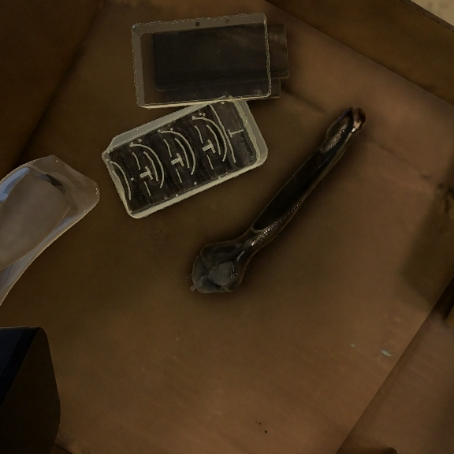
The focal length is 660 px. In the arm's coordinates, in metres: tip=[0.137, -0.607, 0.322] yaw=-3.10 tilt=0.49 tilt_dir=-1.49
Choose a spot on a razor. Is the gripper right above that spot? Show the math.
Razor: at (211, 268)
Going straight down, the gripper lands at: (292, 268)
Error right in the picture ≈ -0.043 m
Error up in the picture ≈ 0.000 m
Picture right, in the arm's axes = (cos(yaw), sin(yaw)) = (cos(-3.10), sin(-3.10)) = (-0.999, -0.042)
Picture up, in the arm's axes = (-sin(yaw), cos(yaw)) = (0.042, -0.999)
Move = error right × picture right + error up × picture up = -0.043 × (-0.999, -0.042) + 0.000 × (0.042, -0.999) = (0.043, 0.002) m
Target = tip + move = (0.137, -0.607) + (0.043, 0.002) = (0.180, -0.605) m
Distance to move = √(0.043² + 0.002²) = 0.043 m
Lined up (within 0.02 m)? 0.043 ≥ 0.02, so no
